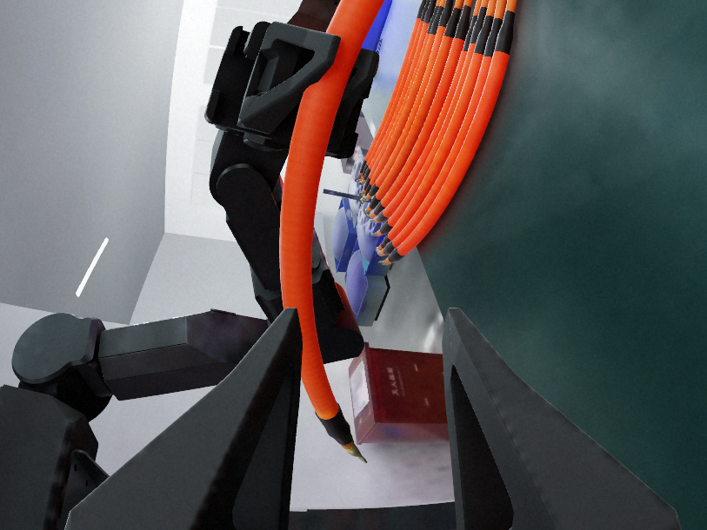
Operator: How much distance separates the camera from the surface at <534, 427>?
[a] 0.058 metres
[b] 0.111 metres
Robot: [a]
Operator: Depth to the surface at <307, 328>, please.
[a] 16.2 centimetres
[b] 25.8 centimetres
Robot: [b]
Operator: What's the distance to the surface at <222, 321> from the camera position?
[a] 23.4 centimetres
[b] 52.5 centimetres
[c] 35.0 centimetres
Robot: [b]
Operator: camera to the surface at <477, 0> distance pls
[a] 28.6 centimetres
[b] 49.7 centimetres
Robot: [b]
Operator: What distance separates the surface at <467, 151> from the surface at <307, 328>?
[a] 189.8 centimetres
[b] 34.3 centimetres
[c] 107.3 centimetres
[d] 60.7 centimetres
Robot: [b]
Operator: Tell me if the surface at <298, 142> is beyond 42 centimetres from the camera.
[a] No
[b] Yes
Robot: [a]
